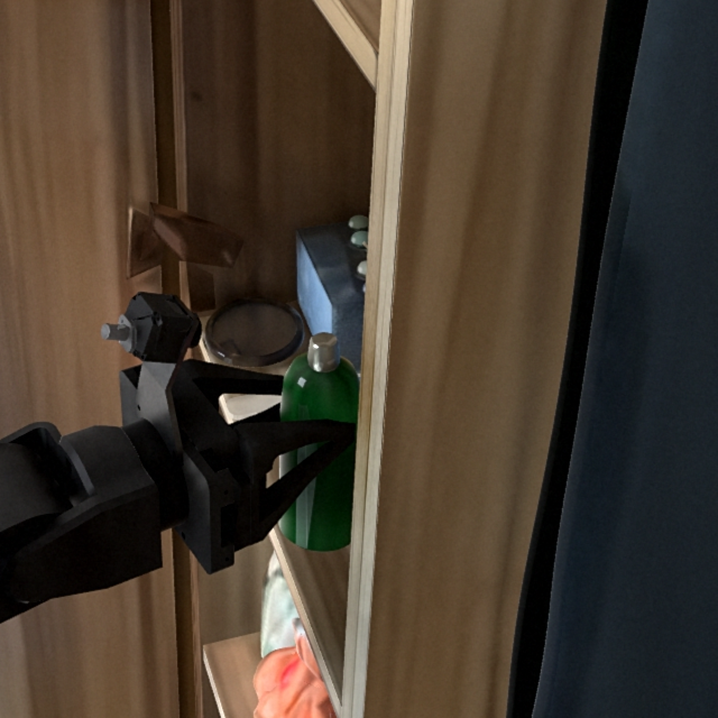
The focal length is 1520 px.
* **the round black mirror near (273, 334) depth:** 42.6 inches
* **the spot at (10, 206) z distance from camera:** 40.0 inches
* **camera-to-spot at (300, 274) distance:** 43.4 inches
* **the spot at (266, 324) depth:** 42.9 inches
